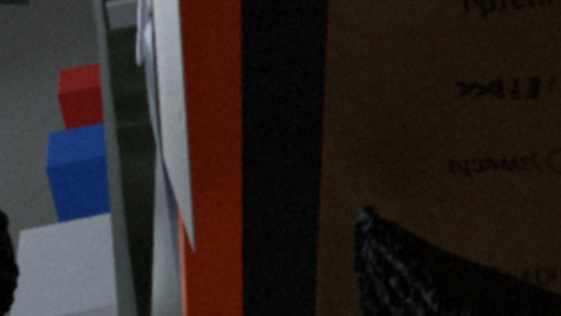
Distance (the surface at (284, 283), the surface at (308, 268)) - 8 millimetres.
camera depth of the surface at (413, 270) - 148 millimetres.
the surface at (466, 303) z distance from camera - 128 millimetres.
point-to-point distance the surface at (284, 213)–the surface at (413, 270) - 115 millimetres.
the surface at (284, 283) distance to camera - 274 millimetres.
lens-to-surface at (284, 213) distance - 261 millimetres.
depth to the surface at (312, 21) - 233 millimetres.
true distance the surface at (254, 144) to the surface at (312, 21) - 38 millimetres.
